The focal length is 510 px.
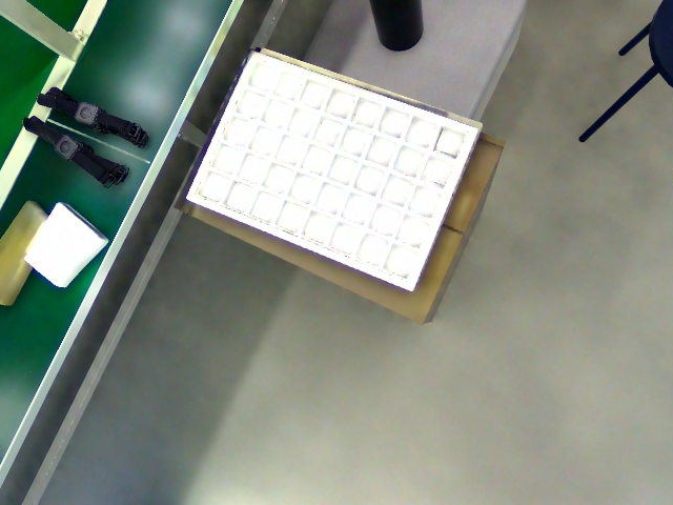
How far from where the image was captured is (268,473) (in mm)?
1589

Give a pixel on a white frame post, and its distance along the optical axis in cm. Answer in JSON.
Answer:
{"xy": [45, 32], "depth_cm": 93.3}

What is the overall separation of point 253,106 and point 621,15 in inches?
49.06

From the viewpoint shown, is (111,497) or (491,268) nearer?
(491,268)

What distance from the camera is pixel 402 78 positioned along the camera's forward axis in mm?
1389

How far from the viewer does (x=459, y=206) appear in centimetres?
96.6

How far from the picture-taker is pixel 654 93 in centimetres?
148.6

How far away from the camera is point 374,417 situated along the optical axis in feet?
5.058

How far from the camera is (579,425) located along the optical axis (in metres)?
1.416

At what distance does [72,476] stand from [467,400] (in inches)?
52.24

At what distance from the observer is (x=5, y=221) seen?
1.007m

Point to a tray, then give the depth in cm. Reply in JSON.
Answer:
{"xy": [433, 109], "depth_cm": 97.6}

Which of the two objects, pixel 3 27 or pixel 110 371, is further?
pixel 110 371

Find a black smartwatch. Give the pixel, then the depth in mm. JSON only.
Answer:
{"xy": [60, 140], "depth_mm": 946}

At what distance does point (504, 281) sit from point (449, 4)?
2.651 ft

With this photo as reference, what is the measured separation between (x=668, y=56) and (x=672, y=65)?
23mm

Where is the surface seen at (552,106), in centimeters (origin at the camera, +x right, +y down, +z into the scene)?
(67.4, -45.4, 154.6)

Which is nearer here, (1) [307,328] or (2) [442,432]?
(2) [442,432]

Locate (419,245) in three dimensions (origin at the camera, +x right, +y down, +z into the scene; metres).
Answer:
(0.157, -0.013, 0.952)

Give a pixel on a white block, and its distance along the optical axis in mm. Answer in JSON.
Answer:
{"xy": [70, 251], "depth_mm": 940}

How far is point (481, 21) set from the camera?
1.362m
